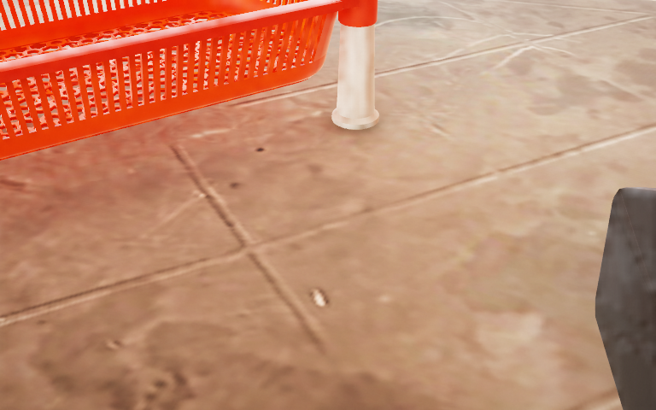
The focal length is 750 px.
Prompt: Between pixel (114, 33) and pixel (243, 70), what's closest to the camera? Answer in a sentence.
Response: In this photo, of pixel (114, 33) and pixel (243, 70), the one closer to the camera is pixel (243, 70).

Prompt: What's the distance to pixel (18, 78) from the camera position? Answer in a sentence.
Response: From the lens, pixel (18, 78) is about 37 centimetres away.

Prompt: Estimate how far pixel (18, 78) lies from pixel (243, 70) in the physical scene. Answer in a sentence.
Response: The distance from pixel (243, 70) to pixel (18, 78) is 14 centimetres.

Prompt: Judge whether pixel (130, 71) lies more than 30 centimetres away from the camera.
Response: Yes

